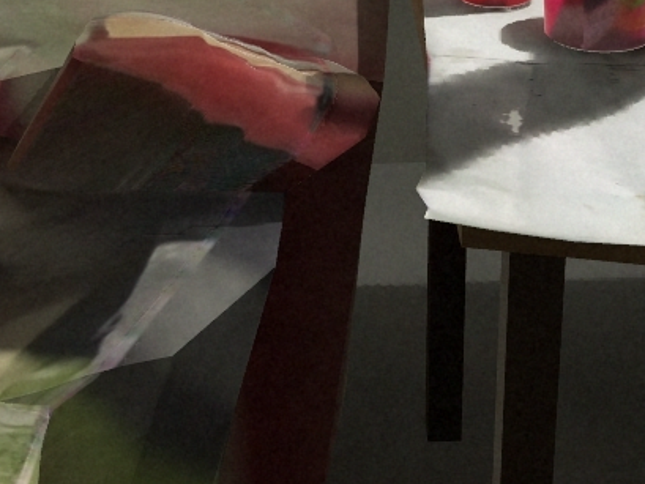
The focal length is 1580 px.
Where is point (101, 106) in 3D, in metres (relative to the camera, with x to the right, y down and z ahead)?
(-0.215, -0.132, 1.549)

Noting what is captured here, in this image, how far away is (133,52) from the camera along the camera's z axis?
152.7 centimetres

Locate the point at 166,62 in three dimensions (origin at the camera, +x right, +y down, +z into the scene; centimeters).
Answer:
(-14.9, -17.2, 151.2)

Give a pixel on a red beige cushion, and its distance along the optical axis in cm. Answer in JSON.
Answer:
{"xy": [119, 115], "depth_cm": 154.5}

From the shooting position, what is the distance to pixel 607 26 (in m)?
1.36

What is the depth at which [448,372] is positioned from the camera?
2.08 meters

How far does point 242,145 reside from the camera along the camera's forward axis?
1499 millimetres

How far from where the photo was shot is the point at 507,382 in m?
1.30

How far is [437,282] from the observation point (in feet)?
6.61

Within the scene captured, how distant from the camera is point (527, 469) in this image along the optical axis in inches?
52.83

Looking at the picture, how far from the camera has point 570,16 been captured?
53.70 inches
